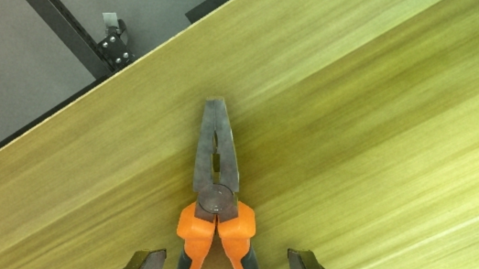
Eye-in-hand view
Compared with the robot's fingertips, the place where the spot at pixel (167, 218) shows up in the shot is higher.
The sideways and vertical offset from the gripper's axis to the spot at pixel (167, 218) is 3.7cm left and 1.7cm up.
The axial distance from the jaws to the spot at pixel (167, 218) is 0.7cm.
